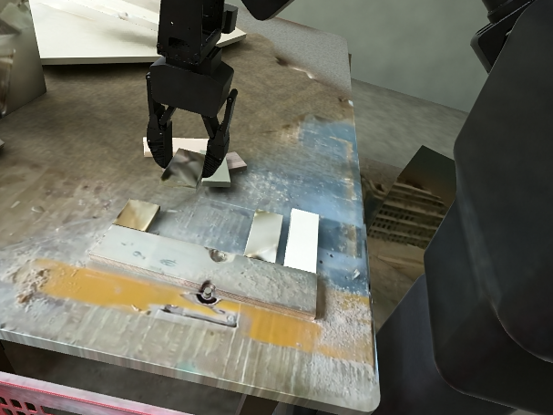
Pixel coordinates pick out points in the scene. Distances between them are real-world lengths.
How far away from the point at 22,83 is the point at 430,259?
767 mm

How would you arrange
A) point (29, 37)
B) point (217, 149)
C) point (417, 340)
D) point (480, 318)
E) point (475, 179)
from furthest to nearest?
point (29, 37) → point (417, 340) → point (217, 149) → point (475, 179) → point (480, 318)

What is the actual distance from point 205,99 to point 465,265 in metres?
0.34

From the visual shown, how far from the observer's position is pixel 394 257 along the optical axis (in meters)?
1.69

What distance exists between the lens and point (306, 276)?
524 mm

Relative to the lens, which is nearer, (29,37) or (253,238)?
(253,238)

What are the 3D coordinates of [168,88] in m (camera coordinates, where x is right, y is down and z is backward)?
(-0.119, -0.131, -0.405)

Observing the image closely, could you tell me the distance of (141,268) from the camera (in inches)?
18.78

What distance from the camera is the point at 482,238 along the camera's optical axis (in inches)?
13.56

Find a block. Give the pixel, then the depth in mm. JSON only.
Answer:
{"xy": [185, 175], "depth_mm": 486}

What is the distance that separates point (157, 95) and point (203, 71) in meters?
0.06

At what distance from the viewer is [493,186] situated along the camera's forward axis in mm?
348

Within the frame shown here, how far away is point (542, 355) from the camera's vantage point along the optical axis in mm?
271

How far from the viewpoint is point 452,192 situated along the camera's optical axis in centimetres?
152.5

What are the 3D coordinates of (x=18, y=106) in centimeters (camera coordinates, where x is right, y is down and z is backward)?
(-47.9, -18.8, -68.7)

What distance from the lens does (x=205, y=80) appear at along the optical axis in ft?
1.29

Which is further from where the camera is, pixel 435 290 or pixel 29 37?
pixel 29 37

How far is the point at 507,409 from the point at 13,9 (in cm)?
94.1
